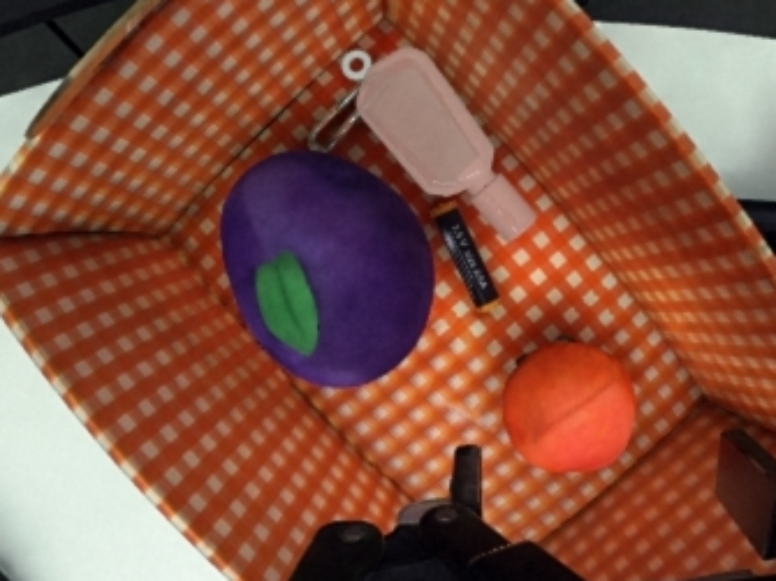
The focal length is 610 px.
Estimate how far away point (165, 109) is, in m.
0.168
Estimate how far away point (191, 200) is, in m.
0.222
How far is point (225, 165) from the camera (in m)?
0.220
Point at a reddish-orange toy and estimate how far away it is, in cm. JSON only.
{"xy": [582, 390], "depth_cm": 20.3}
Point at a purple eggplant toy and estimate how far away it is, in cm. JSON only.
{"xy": [334, 302], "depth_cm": 17.3}
